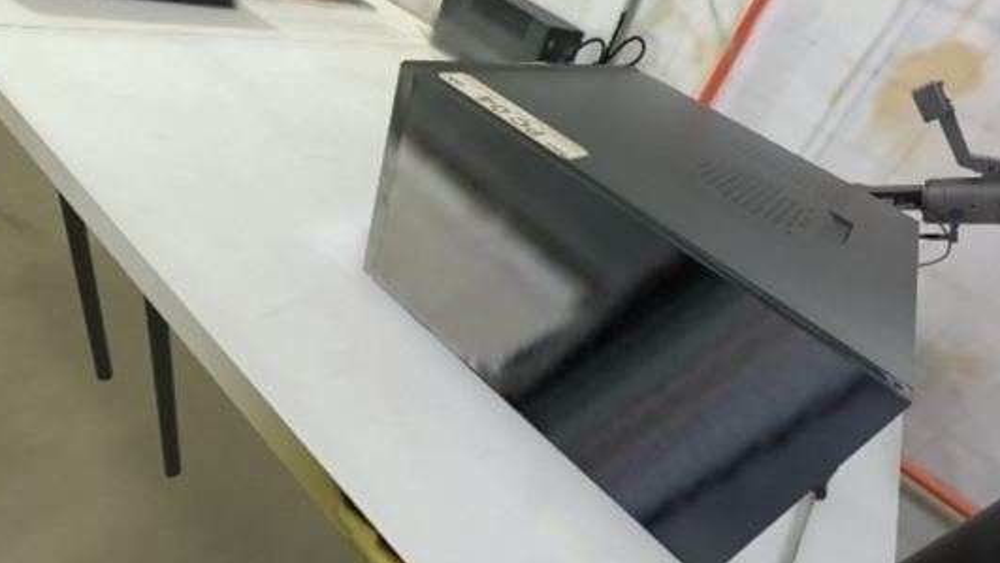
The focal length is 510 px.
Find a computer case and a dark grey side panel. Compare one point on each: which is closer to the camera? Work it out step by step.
Computer case: pixel (750, 383), depth ≈ 25.5 cm
Dark grey side panel: pixel (818, 217), depth ≈ 37.7 cm
Comparison: 25.5 < 37.7
Closer to the camera: computer case
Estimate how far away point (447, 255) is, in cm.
35.7
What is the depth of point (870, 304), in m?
0.284
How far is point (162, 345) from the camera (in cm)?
73.7
